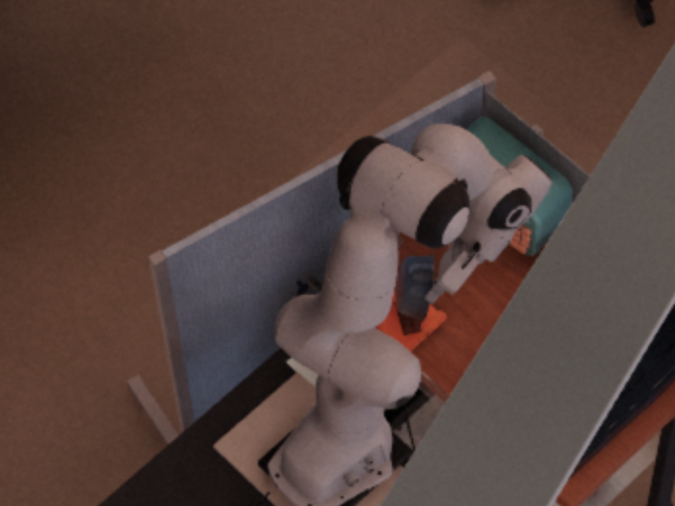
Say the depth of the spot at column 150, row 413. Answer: 5.3 m
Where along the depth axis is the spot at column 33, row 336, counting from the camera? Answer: 5.4 m
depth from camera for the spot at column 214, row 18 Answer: 5.8 m
